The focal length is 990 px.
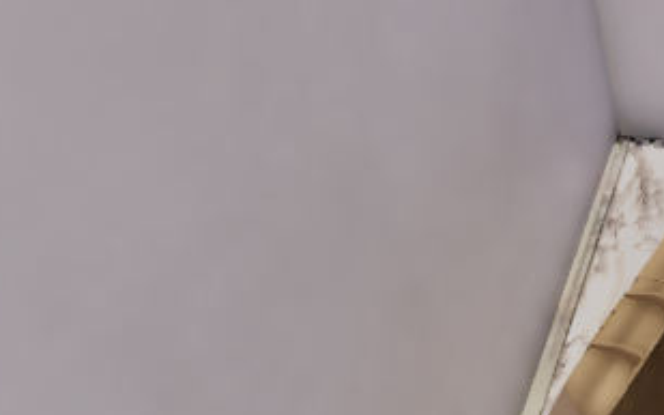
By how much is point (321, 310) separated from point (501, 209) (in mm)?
363

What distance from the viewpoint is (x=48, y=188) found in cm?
55.3

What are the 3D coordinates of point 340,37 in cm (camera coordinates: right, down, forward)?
(0.7, -13.3, 77.0)

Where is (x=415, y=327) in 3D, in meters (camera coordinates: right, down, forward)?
(0.081, 0.113, 0.946)

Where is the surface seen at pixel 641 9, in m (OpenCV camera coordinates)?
(0.416, -0.265, 1.273)

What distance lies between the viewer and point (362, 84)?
0.807m

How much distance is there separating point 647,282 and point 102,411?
0.447m

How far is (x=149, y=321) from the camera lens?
2.082ft

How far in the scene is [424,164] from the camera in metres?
0.919

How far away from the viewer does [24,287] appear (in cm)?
55.1

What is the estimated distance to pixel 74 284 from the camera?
0.579 meters

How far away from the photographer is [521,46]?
1.086 metres

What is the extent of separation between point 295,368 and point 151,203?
0.218m

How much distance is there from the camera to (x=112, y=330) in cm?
61.0

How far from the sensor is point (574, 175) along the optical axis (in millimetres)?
1305
